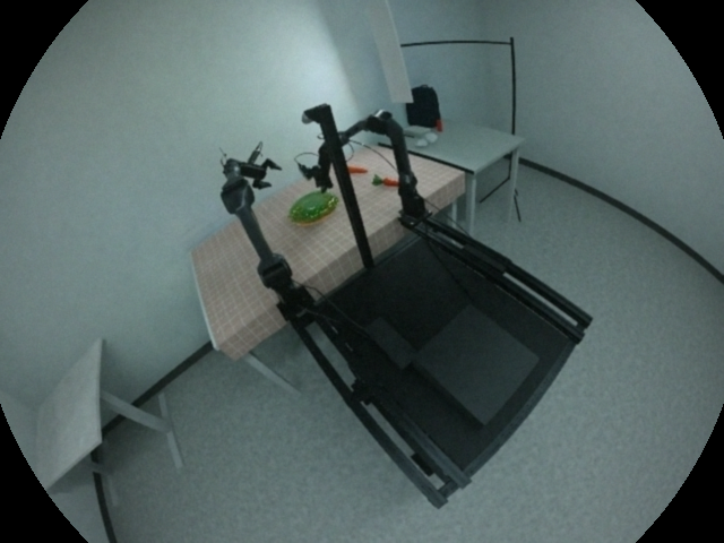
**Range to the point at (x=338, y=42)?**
about 1.20 meters

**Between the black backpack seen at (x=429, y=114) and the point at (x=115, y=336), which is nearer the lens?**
the point at (x=115, y=336)

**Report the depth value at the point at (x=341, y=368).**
about 1.49 meters

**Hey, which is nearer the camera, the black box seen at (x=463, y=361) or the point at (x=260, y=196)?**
the black box seen at (x=463, y=361)

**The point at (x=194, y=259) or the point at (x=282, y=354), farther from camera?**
the point at (x=282, y=354)

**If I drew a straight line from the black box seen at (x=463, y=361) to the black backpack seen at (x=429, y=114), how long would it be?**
about 1.75 meters

